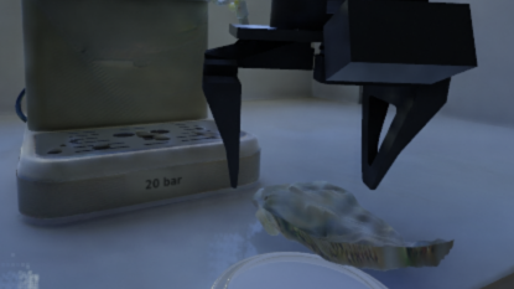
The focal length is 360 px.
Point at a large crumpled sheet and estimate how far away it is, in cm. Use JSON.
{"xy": [327, 226], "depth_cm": 17.2}
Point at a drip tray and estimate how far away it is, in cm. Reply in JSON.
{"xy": [99, 137], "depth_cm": 30.4}
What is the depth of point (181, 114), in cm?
38.3
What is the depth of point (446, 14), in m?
0.119
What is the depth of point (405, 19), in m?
0.118
